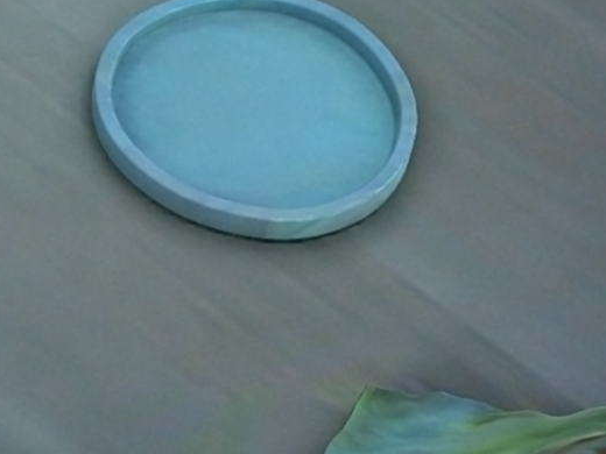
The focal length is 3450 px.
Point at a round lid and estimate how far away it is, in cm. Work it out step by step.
Location: (216, 116)
Endpoints: (95, 71), (411, 150)
Size in pixels = sqrt((411 - 95)^2 + (150 - 71)^2) = 326 px
True size: about 6.9 cm
Distance = focal length * true size / size in pixels = 3450 * 6.9 / 326 = 73.0 cm
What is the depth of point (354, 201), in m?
0.712
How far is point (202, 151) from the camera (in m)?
0.724
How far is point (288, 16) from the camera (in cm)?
76.0
